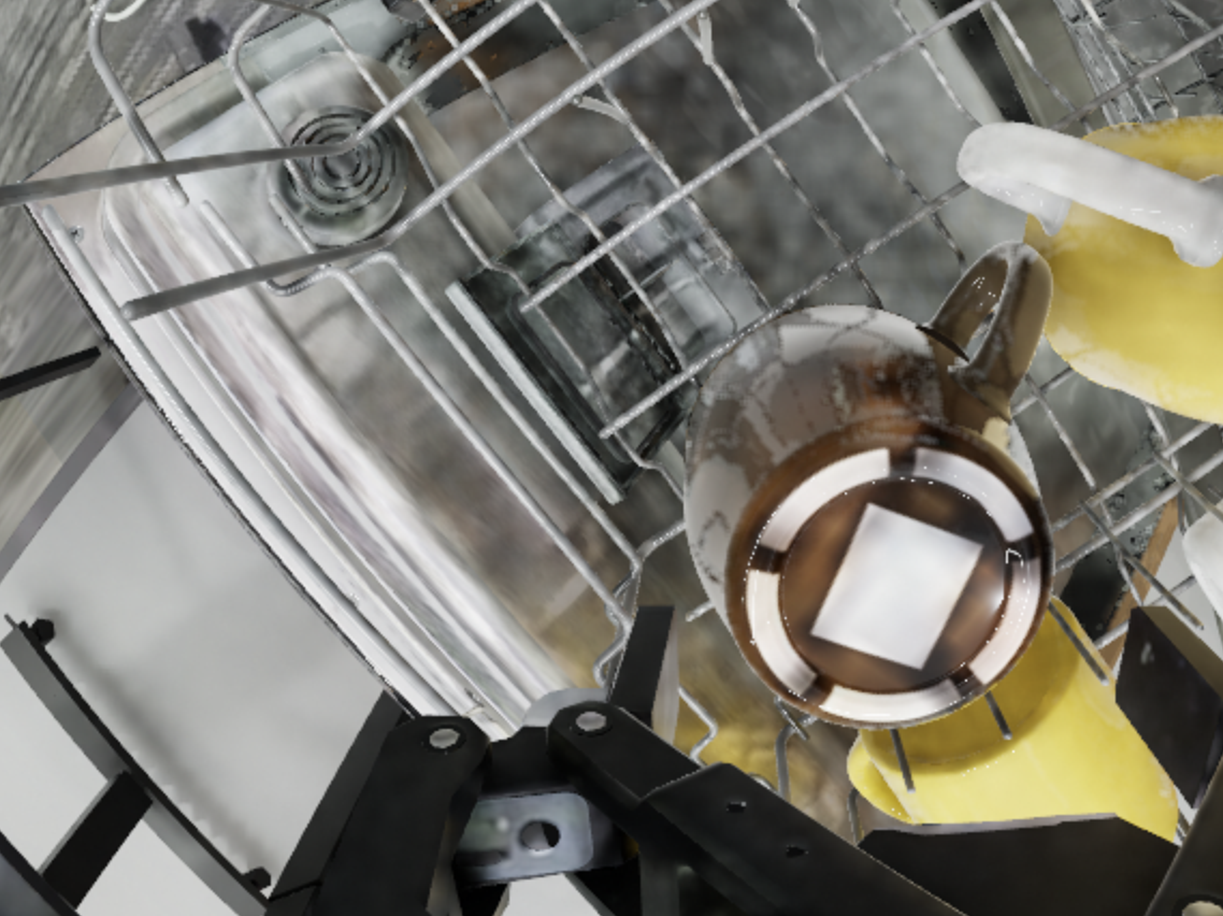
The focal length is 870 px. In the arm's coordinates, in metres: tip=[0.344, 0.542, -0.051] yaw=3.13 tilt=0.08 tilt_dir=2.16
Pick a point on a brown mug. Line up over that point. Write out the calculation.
Brown mug: at (903, 487)
Spot straight below the gripper: (888, 594)
Offset right in the image ≈ 0.002 m
Offset up in the image ≈ 0.024 m
Image right, in the arm's axes = (cos(yaw), sin(yaw)) = (cos(3.13), sin(3.13)) = (-1.000, 0.012)
Image up, in the arm's axes = (-sin(yaw), cos(yaw)) = (-0.012, -1.000)
Move = offset right * image right + offset up * image up = 0.002 * (-1.000, 0.012) + 0.024 * (-0.012, -1.000) = (-0.002, -0.024) m
Target = tip + move = (0.344, 0.542) + (-0.002, -0.024) = (0.342, 0.518) m
Length of the move = sqrt((-0.002)^2 + (-0.024)^2) = 0.024 m
Lined up before the move (within 0.02 m)? 0.024 >= 0.02, so no
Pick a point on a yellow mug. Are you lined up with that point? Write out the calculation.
Yellow mug: at (1209, 289)
Spot straight below the gripper: (888, 594)
Offset right in the image ≈ 0.068 m
Offset up in the image ≈ 0.067 m
Image right, in the arm's axes = (cos(yaw), sin(yaw)) = (cos(3.13), sin(3.13)) = (-1.000, 0.012)
Image up, in the arm's axes = (-sin(yaw), cos(yaw)) = (-0.012, -1.000)
Move = offset right * image right + offset up * image up = 0.068 * (-1.000, 0.012) + 0.067 * (-0.012, -1.000) = (-0.069, -0.066) m
Target = tip + move = (0.344, 0.542) + (-0.069, -0.066) = (0.275, 0.476) m
Length of the move = sqrt((-0.069)^2 + (-0.066)^2) = 0.095 m
Lined up (within 0.02 m)? 0.095 >= 0.02, so no
